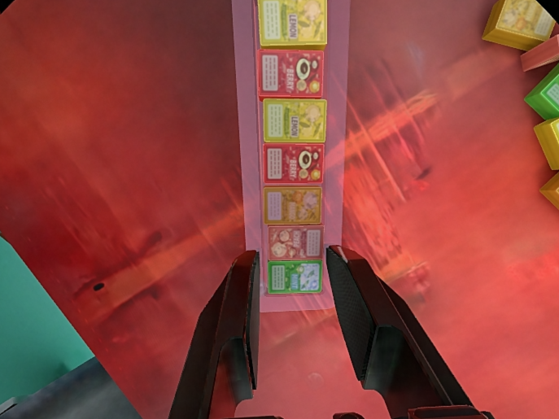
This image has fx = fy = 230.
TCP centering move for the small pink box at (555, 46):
Right: 115mm, up: 86mm
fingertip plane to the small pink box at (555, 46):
27mm
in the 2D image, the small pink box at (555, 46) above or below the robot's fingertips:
Above
